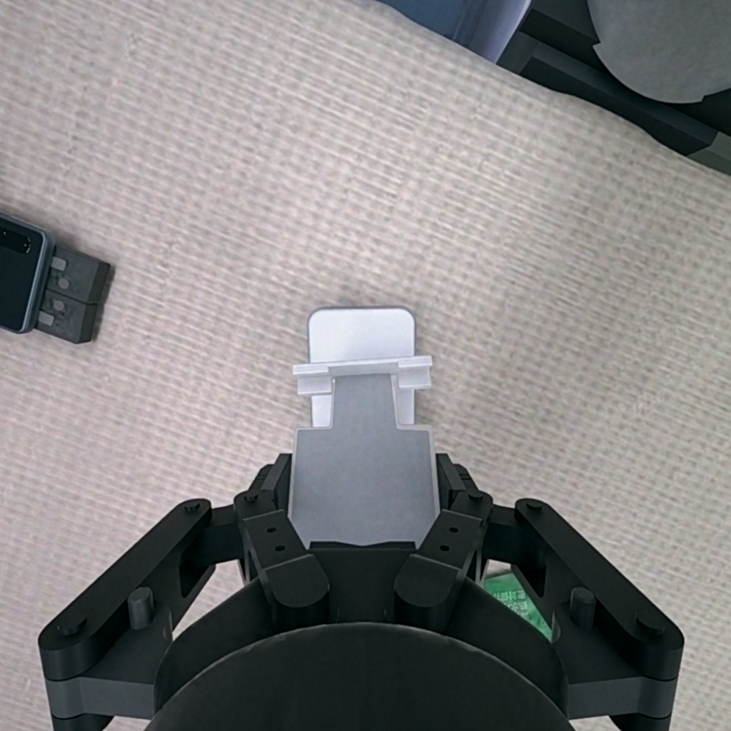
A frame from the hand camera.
> Tell me the sideways distance I'd have to cover to line up with the dark grey folded stand at x=71, y=279. Use millimetres.
Left: 199 mm.
> In gripper-forward terms, how far away is the dark grey folded stand at x=71, y=279 from the tips in millimetres?
About 102 mm.
